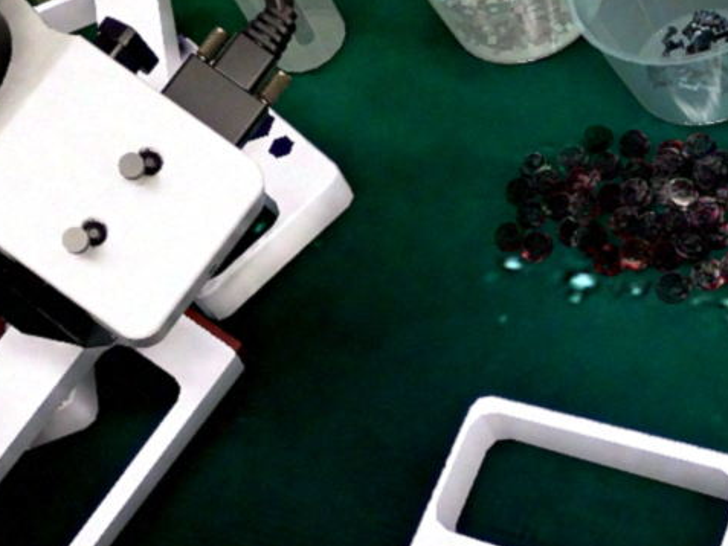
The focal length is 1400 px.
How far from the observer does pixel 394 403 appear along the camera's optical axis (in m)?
0.437

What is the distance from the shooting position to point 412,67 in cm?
50.7

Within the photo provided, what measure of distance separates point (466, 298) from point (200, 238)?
6.20 inches

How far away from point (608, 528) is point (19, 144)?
19.5cm

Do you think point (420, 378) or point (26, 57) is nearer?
point (26, 57)

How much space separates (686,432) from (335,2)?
0.747ft

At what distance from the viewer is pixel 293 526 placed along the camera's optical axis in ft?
1.400

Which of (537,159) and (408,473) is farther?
(537,159)

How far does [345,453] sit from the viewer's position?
1.423 ft

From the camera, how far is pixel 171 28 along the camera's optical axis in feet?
1.714

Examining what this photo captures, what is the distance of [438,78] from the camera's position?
1.640 feet

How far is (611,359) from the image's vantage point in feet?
1.376

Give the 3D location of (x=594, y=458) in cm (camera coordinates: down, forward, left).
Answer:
(5.3, 40.1, -6.5)

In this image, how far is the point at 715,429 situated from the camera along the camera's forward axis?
0.397m

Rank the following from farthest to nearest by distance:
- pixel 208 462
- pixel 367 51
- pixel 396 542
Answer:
pixel 367 51 → pixel 208 462 → pixel 396 542

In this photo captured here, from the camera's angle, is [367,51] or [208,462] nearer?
[208,462]

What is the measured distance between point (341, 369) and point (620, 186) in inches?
4.16

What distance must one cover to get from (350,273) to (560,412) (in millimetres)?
101

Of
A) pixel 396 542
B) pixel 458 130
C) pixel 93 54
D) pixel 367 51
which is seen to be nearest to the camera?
pixel 93 54

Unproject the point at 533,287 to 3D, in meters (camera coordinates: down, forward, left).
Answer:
(0.005, 0.441, -0.053)

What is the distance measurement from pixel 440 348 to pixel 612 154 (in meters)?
0.084

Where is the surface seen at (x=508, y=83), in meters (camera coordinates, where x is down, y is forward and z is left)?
(-0.066, 0.488, -0.050)

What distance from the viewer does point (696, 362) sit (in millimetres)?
409
